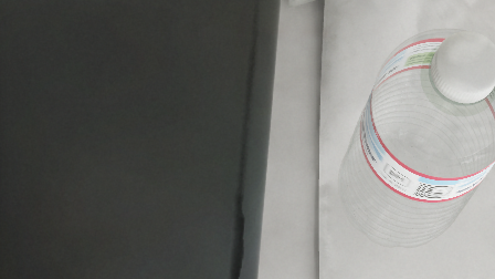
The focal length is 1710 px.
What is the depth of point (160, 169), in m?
0.636
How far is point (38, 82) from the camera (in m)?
0.644
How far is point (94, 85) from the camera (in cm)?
64.6
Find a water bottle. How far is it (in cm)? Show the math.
Pixel: (409, 121)
Edges: (365, 104), (486, 175)
Size in pixels = √((486 - 365)² + (175 - 104)²) = 140 px
True size ≈ 6.0 cm
Distance from the camera = focal length × true size / size in pixels = 1710 × 6.0 / 140 = 73.3 cm
